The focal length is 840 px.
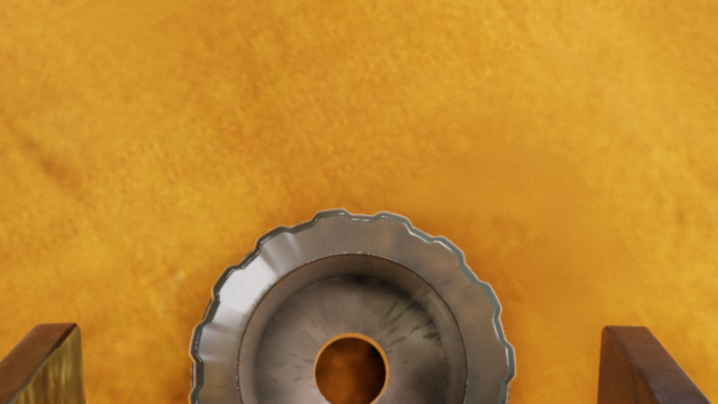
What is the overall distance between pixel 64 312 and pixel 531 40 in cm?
12.1

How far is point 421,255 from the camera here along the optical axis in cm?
15.2

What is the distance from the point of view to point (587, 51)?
197mm

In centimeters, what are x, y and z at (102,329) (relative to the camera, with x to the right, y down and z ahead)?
(-5.5, 2.7, 17.8)

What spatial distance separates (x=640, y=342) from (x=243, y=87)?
0.11 meters

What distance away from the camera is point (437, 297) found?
15.2 centimetres

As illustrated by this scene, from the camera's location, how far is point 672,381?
116 mm

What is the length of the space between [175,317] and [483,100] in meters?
0.08

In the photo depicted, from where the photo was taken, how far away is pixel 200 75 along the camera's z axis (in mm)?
193

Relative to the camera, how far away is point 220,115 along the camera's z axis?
191 millimetres

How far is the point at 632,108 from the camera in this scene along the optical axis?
19.3cm

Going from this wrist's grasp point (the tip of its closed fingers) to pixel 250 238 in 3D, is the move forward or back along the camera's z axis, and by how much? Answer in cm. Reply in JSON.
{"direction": "forward", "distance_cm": 3.1}

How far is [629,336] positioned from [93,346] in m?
0.11

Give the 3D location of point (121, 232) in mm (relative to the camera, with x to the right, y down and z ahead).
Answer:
(-52, 7, 184)

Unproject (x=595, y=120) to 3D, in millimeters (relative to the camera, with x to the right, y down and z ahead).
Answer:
(54, -19, 192)

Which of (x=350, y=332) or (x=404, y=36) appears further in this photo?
(x=404, y=36)

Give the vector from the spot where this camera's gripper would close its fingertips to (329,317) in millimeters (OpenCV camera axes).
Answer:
(-2, -4, 13)

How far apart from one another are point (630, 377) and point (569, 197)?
0.232 feet

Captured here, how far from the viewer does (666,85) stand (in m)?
0.20

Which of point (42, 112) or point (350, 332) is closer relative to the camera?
point (350, 332)

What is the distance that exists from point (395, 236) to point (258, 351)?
3.7cm

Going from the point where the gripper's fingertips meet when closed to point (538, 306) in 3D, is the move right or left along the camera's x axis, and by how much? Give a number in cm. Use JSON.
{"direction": "right", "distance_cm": 4.2}

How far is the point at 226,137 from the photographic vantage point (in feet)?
0.62

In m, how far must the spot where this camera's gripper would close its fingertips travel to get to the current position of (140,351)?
0.05
